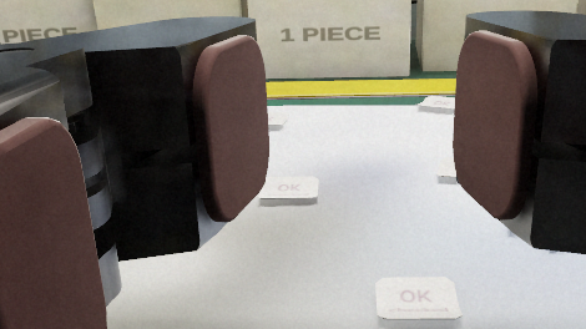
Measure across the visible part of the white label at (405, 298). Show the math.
Real size ≈ 2.0 cm
Opposite edges: (376, 299), (456, 297)
Apparent size = sqrt((456 - 376)^2 + (299 - 297)^2) = 80 px
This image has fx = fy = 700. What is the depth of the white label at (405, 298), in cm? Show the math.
Depth = focal length * real size / apparent size = 700 * 2.0 / 80 = 17.5 cm
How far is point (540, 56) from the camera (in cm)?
10.5
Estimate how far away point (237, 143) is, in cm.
12.3
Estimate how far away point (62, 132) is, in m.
0.070
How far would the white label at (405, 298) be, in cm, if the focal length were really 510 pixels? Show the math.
Depth = focal length * real size / apparent size = 510 * 2.0 / 80 = 12.8 cm
